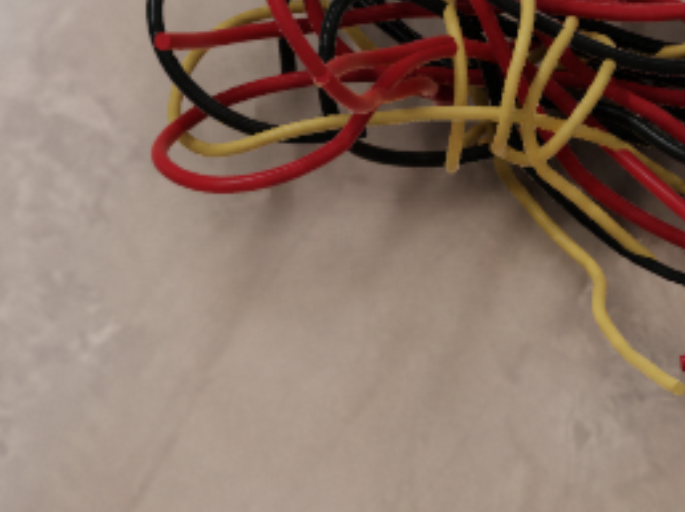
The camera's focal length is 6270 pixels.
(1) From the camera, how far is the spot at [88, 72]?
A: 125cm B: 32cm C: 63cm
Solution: A
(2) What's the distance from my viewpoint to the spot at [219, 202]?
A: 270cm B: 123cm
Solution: B
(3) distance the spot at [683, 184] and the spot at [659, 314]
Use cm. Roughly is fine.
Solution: 3cm
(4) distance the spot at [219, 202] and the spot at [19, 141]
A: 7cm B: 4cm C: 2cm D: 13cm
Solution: B
